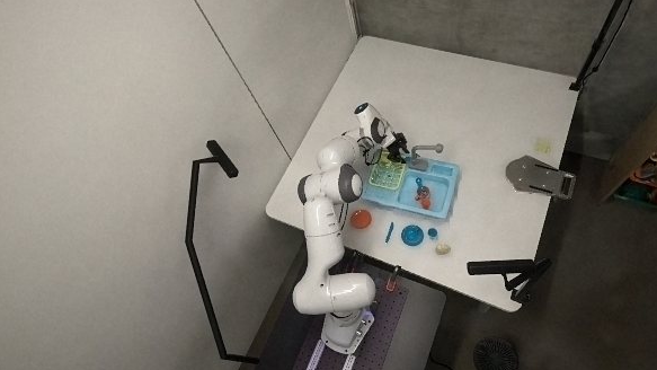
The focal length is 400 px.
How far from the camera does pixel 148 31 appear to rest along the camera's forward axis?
3.582 ft

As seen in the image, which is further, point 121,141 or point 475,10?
point 475,10

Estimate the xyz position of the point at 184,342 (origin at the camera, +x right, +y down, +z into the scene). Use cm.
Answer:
(-61.5, 67.2, 172.6)

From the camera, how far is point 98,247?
1177 millimetres

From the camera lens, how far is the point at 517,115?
1.904 meters

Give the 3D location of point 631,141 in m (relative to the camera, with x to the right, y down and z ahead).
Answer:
(1.564, -0.224, 2.005)

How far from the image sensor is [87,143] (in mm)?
1042

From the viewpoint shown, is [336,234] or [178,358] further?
[178,358]

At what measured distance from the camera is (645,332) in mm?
1953

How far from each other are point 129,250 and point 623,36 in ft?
6.927

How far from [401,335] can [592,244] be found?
141.0 centimetres

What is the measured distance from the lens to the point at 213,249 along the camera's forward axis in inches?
66.97

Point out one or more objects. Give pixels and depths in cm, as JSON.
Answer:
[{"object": "light blue toy sink", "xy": [419, 166], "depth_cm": 177.1}, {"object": "yellow-green dish rack", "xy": [382, 156], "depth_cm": 187.8}, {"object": "grey metal plate", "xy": [525, 179], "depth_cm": 173.4}]

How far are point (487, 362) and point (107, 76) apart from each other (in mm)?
2092

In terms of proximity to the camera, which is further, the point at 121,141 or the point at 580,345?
the point at 580,345

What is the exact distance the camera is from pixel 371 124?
1.525 m

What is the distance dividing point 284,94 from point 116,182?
0.867m

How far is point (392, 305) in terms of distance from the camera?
152.2 cm
